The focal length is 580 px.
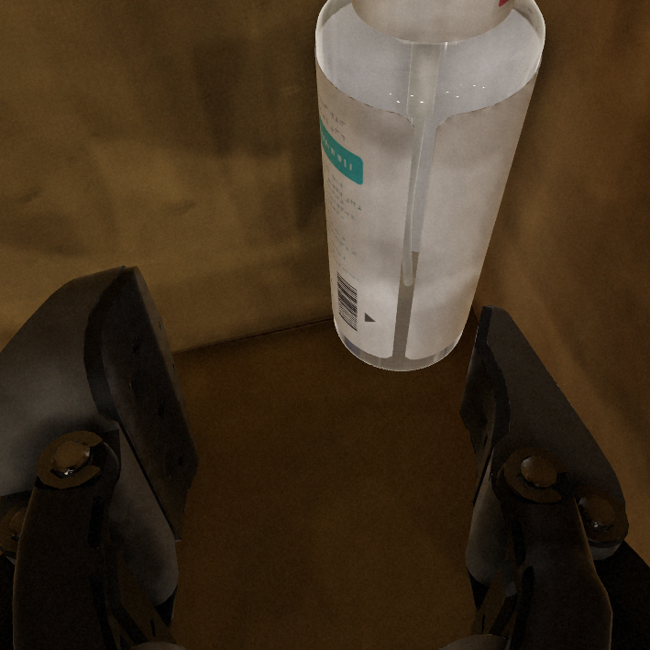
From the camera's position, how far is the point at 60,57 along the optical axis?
0.113 m

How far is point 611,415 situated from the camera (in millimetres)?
111

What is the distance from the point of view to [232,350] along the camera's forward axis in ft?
0.665

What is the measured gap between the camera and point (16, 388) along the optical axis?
8.2 centimetres

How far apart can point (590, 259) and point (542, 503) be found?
1.97 inches

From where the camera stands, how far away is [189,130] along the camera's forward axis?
13.1 cm

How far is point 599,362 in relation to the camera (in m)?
0.111

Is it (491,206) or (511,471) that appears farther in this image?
(491,206)

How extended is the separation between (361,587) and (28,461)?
0.102m

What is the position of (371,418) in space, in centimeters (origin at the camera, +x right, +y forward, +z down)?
(1.5, 18.2, 3.0)

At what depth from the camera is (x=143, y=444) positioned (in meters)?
0.101

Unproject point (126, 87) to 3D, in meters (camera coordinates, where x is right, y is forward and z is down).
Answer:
(-0.041, 0.120, -0.049)

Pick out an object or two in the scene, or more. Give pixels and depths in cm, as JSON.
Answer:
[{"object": "spray bottle", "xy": [434, 161], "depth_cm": 9.9}]

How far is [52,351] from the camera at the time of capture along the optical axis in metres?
0.084

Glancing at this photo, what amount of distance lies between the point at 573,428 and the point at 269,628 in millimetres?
103

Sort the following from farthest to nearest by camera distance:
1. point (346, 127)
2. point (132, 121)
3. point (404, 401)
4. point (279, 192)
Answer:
point (404, 401) > point (279, 192) > point (132, 121) > point (346, 127)

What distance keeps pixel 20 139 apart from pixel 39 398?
7.1cm

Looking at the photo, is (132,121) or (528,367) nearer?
(528,367)
